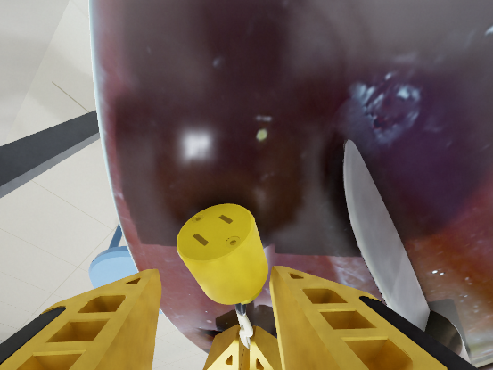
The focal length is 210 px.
est. length of the yellow electrical connector located at <210, 244>:
4.0 cm.
object width the yellow electrical connector located at <210, 244>:
2.8 cm.
